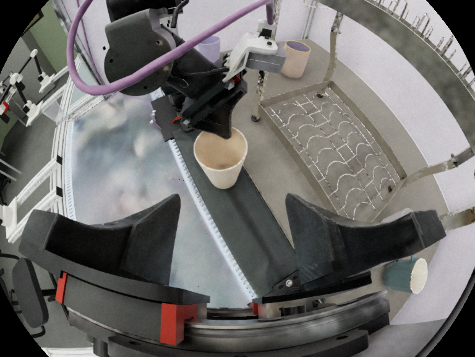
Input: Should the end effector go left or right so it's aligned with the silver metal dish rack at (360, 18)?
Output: Right.
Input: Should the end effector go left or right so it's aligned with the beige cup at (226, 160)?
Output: Left.
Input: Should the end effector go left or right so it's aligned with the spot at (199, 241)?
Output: Left.
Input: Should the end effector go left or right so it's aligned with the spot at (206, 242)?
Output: Left.
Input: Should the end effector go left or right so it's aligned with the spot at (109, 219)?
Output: Left.
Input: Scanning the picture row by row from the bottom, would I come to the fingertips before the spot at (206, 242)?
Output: No.
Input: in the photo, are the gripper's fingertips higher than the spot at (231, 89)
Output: No.
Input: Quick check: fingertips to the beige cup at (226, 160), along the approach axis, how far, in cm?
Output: Approx. 19.7 cm.
